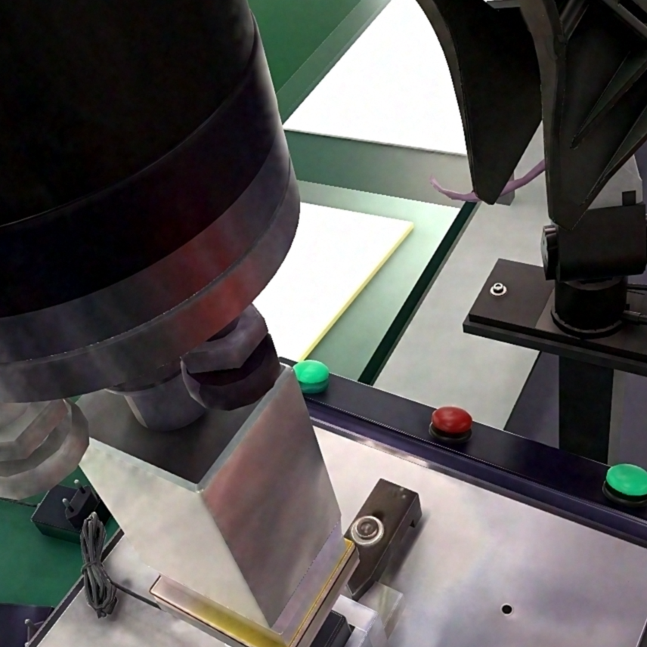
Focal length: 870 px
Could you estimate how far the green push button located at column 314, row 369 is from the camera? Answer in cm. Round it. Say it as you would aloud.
Seventy centimetres.
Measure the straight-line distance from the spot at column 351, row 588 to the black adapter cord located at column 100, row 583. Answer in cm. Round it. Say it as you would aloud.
Seventeen centimetres.
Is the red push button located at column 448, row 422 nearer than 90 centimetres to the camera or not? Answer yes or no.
Yes.
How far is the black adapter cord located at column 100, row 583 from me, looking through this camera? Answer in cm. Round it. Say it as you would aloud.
Fifty-eight centimetres.
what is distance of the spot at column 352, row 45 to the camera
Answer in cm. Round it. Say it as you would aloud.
One hundred twenty-five centimetres.
